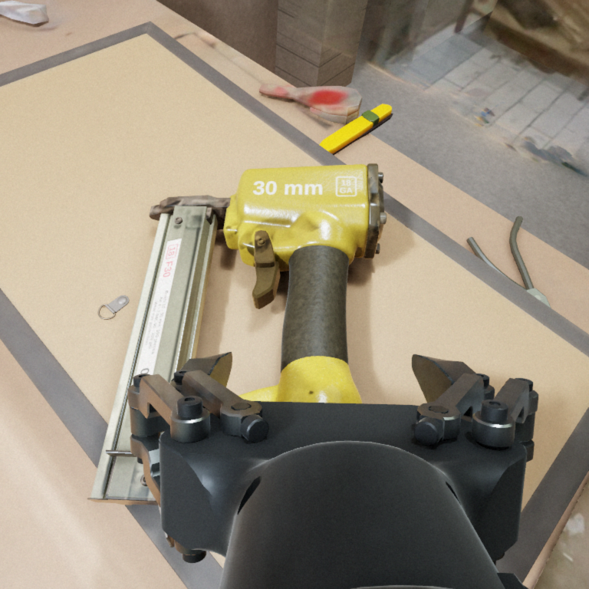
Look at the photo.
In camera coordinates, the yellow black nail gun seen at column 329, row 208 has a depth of 12.2 inches.
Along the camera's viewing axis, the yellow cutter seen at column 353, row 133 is 22.0 inches out.
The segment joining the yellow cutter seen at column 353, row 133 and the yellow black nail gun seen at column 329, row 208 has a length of 11.4 inches.
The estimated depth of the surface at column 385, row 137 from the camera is 79.4 inches.
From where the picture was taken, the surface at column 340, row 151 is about 21.9 inches away.
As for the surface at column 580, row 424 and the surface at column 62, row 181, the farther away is the surface at column 62, row 181.
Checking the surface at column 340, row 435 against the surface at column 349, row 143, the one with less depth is the surface at column 340, row 435.
